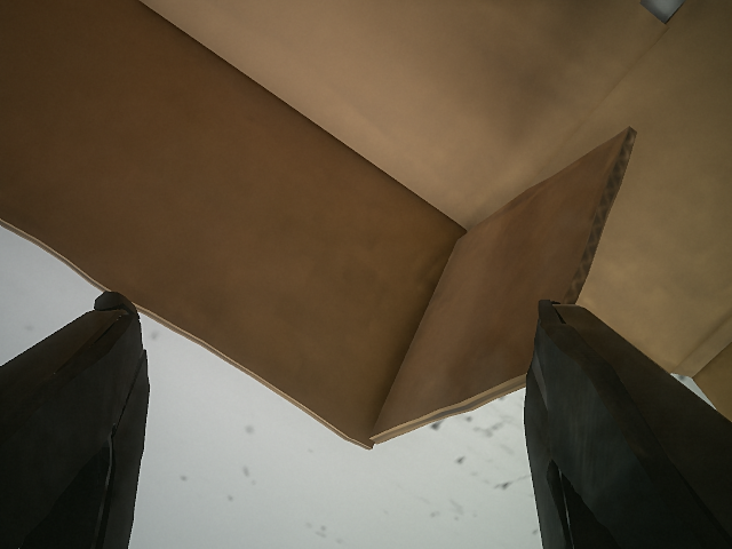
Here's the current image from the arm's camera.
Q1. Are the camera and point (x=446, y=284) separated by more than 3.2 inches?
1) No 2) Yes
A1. 2

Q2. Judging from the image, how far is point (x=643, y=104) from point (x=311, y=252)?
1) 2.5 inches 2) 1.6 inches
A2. 1

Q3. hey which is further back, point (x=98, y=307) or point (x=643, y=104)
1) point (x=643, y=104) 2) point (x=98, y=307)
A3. 1

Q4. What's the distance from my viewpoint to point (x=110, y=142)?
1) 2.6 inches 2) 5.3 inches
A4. 2

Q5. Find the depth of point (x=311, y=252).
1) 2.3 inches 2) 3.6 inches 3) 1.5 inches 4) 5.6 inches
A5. 4

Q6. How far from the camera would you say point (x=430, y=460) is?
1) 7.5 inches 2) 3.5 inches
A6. 1

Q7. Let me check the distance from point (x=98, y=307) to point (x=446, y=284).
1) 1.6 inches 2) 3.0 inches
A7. 2

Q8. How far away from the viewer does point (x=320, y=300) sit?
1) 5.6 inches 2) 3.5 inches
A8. 1

